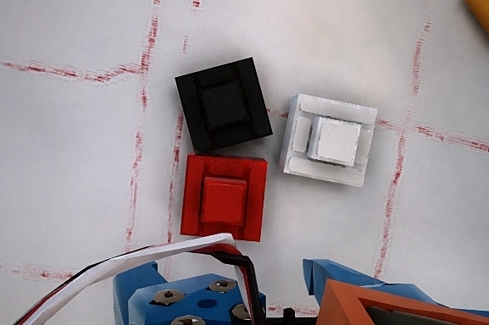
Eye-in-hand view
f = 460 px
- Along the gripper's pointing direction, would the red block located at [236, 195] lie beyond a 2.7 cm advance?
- No
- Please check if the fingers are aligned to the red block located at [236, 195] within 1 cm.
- No
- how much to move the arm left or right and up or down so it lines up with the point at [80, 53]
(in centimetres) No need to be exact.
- Left by 7 cm; up by 8 cm
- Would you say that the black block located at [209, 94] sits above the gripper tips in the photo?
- Yes
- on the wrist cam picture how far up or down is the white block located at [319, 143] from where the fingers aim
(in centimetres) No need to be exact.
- Up by 4 cm
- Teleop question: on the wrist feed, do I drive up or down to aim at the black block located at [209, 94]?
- Up
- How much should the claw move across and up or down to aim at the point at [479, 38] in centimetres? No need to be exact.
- Right by 10 cm; up by 8 cm
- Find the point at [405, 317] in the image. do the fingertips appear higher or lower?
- Higher
